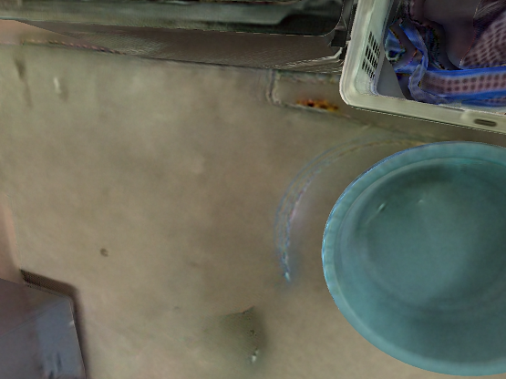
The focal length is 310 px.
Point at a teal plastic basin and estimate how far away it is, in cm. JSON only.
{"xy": [453, 255], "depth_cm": 50.3}
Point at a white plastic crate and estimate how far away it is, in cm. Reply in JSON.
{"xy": [364, 84], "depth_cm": 40.5}
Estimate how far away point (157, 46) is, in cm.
47.8
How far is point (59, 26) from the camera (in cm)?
43.2
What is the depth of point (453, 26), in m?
0.366
